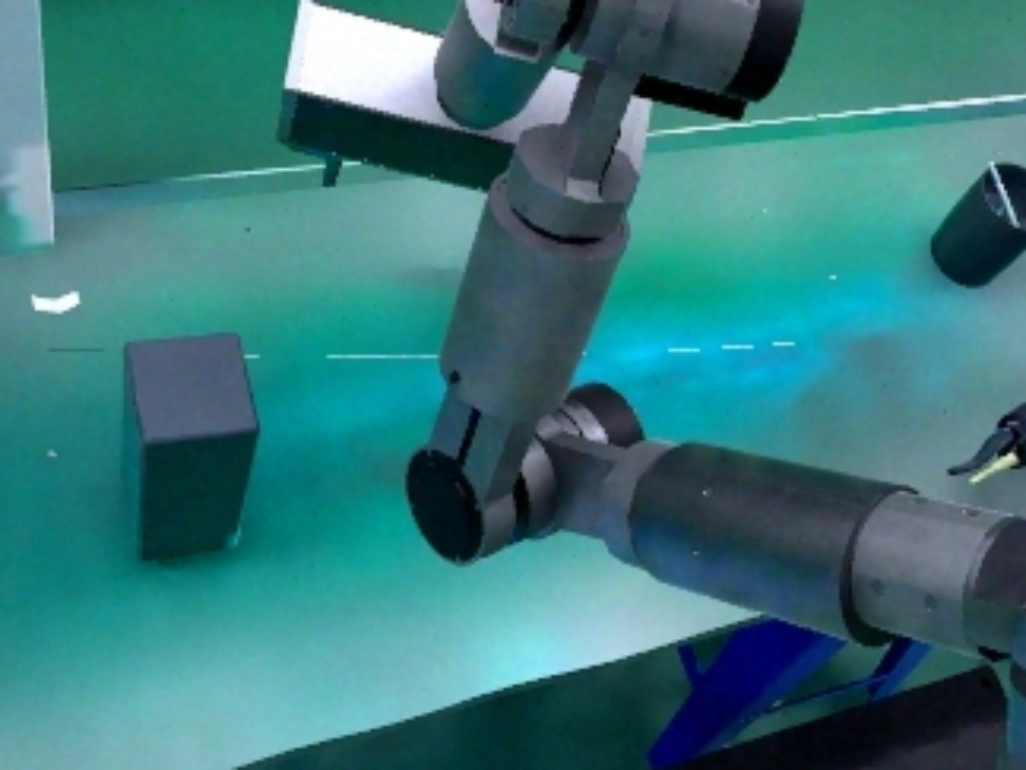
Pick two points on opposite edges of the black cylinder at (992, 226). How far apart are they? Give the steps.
Real size ≈ 6.7 cm
Endpoints: (962, 196), (1019, 253)
Apparent size = √((1019 − 962)² + (253 − 196)²) = 81 px
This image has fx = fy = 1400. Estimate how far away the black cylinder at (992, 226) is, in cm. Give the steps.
Distance = focal length × real size / apparent size = 1400 × 6.7 / 81 = 115.8 cm
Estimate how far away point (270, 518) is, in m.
0.919
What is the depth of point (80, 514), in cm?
87.9
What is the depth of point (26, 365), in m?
0.910
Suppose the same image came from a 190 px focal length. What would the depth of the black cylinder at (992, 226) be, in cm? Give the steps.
Distance = focal length × real size / apparent size = 190 × 6.7 / 81 = 15.7 cm
